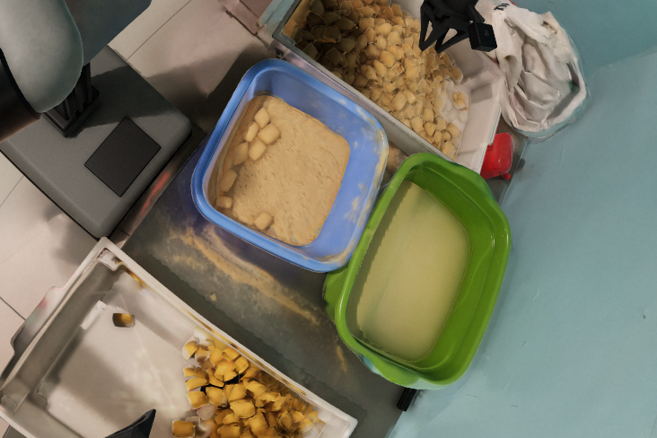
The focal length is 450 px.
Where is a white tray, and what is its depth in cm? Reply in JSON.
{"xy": [70, 331], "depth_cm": 54.5}
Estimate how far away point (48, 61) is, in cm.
24.3
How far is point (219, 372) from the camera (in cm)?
62.8
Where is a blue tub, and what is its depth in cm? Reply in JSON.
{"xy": [328, 105], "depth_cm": 75.3}
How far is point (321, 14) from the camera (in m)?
0.821
